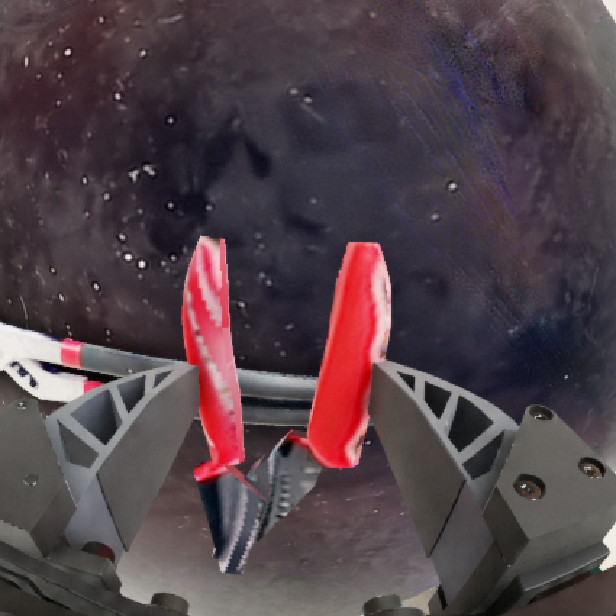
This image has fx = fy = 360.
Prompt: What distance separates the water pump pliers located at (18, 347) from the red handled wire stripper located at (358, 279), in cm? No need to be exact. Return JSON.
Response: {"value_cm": 17}

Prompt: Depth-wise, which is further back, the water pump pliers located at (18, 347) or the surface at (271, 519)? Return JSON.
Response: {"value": "water pump pliers located at (18, 347)"}

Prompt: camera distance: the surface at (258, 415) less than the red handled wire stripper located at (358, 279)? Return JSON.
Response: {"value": false}

